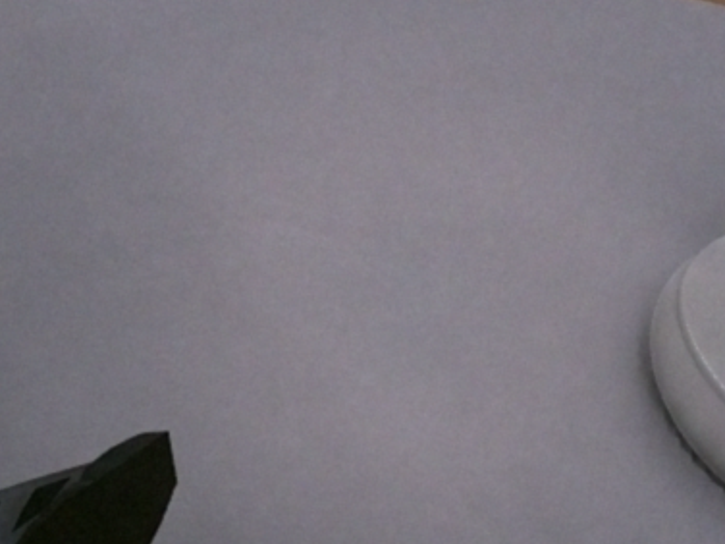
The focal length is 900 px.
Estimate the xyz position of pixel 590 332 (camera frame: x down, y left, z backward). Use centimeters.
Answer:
(2.0, -7.6, -29.5)

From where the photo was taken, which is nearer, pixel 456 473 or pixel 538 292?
pixel 456 473

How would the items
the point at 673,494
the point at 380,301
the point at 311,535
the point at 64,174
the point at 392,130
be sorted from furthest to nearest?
the point at 392,130 > the point at 64,174 > the point at 380,301 > the point at 673,494 > the point at 311,535

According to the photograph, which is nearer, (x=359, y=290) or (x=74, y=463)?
(x=74, y=463)

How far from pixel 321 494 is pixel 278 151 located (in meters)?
0.153

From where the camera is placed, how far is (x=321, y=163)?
0.345m

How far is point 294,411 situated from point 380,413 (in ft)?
0.082

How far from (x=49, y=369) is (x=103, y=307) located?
0.027 meters

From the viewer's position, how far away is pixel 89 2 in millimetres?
409

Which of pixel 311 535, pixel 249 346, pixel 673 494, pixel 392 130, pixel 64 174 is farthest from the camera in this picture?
pixel 392 130

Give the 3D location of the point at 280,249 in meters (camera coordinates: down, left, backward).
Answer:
(-0.007, 0.027, -0.305)

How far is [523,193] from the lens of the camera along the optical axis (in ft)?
1.141

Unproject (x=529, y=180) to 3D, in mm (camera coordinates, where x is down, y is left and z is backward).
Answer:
(-36, -66, -355)

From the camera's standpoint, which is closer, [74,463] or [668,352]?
[74,463]

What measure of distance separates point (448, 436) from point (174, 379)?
0.261 feet

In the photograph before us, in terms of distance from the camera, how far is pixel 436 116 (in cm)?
38.0

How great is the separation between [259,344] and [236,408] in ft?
0.083

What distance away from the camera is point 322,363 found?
0.270m

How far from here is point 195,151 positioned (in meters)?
0.339

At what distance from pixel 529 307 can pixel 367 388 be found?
0.226ft

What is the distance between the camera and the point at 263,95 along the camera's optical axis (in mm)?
374

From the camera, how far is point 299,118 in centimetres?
36.5

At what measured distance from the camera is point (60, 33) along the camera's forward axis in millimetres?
387
